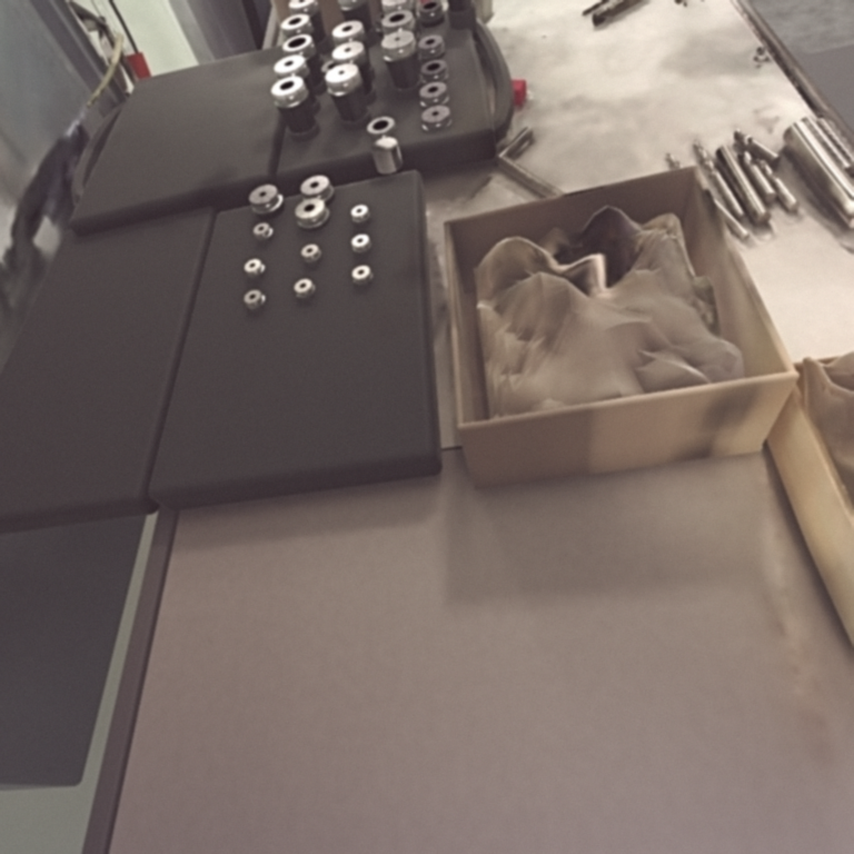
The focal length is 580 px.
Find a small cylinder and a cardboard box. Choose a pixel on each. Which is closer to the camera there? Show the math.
Small cylinder: pixel (394, 161), depth ≈ 46.7 cm
Cardboard box: pixel (689, 356), depth ≈ 29.7 cm
Depths: 29.7 < 46.7
Closer to the camera: cardboard box
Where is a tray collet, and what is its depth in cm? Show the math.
Pixel: (346, 80)
Edge pixels: (331, 97), (363, 88)
Size in pixels = sqrt((363 - 331)^2 + (97 - 88)^2) = 33 px
Physical size ≈ 2.8 cm
Distance = focal length * physical size / size in pixels = 580 * 2.8 / 33 = 49.2 cm
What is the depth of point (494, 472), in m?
0.321
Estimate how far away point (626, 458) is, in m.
0.315
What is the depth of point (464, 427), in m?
0.283
